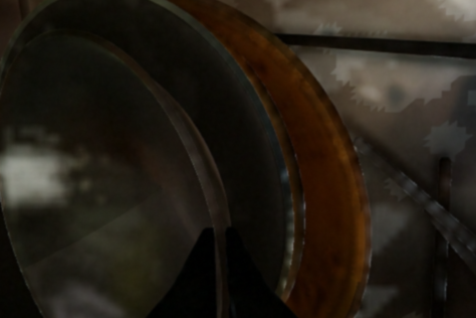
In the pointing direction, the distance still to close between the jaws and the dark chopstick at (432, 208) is four centimetres.
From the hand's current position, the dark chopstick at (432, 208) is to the right.
